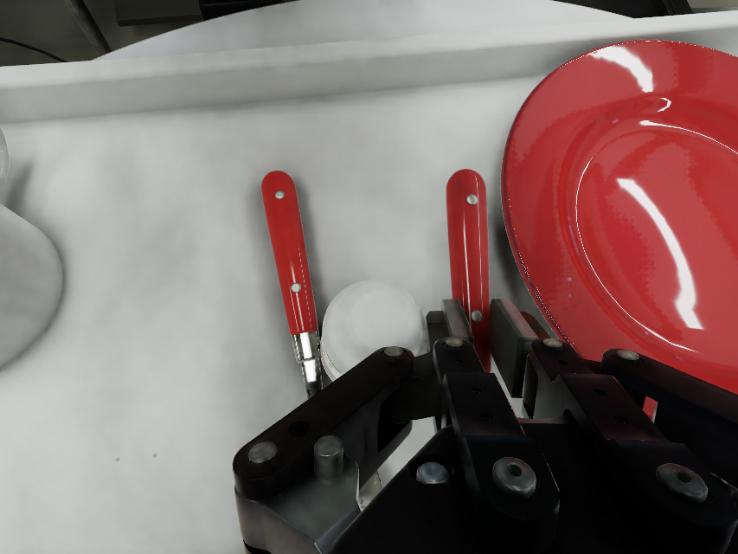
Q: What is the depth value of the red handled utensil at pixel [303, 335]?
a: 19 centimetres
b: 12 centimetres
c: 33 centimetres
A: a
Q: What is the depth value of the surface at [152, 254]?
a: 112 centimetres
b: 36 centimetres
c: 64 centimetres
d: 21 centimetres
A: d
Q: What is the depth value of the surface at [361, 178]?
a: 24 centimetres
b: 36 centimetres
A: a
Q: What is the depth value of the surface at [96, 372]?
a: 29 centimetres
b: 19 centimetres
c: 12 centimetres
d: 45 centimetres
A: b
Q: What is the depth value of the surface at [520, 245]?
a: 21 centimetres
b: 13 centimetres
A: a
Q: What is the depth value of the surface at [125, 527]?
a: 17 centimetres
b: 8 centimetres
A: a
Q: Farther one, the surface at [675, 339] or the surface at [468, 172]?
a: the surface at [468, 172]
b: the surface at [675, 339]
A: b
